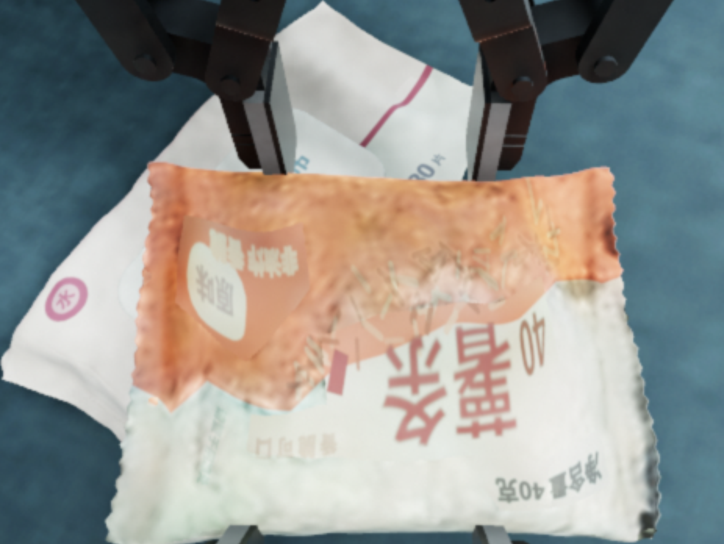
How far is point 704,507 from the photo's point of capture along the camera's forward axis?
21.6 centimetres

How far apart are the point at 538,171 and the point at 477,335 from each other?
11.6 centimetres

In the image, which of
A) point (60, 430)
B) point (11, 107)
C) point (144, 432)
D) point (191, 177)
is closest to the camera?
point (144, 432)

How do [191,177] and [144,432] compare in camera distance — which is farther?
[191,177]

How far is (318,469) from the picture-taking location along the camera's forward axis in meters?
0.161

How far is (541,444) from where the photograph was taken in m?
0.158

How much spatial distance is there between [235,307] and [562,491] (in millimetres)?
91

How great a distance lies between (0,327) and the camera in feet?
0.822

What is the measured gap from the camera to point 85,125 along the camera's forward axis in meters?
0.277

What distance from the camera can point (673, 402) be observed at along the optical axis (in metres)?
0.228

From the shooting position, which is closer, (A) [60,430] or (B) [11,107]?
(A) [60,430]

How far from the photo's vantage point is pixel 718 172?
25.5 cm

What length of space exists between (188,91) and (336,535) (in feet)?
0.591

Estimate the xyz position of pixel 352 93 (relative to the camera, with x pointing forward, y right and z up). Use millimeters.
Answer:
(253, -3, 67)

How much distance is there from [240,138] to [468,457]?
10.2cm

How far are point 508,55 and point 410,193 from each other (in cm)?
4.7

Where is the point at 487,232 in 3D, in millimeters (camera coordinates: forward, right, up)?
(176, 33, 11)

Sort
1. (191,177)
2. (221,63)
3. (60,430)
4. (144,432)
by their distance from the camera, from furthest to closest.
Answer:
(60,430)
(191,177)
(144,432)
(221,63)

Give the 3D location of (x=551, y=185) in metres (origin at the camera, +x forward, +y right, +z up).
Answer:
(0.190, 0.054, 0.025)

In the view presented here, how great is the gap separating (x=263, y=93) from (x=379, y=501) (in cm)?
10.2

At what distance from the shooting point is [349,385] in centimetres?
16.3

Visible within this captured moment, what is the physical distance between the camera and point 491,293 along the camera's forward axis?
0.169m
